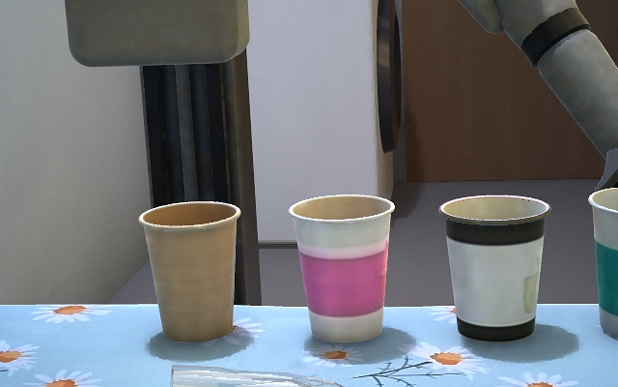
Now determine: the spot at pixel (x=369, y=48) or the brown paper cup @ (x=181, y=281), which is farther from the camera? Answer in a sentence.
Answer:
The spot at pixel (x=369, y=48) is farther.
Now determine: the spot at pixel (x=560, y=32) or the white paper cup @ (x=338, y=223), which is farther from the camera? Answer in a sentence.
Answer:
The spot at pixel (x=560, y=32) is farther.
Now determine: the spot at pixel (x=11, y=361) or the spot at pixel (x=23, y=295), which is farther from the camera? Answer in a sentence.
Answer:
The spot at pixel (x=23, y=295) is farther.
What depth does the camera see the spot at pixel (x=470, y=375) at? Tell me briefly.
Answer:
Close to 0.721 metres.
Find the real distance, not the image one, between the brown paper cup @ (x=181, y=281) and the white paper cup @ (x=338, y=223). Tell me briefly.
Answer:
Just about 0.123 metres.
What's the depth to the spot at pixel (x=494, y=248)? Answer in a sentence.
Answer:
I'd say 0.752 metres.
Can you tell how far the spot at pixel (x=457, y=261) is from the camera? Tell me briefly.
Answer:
Roughly 0.772 metres from the viewpoint.
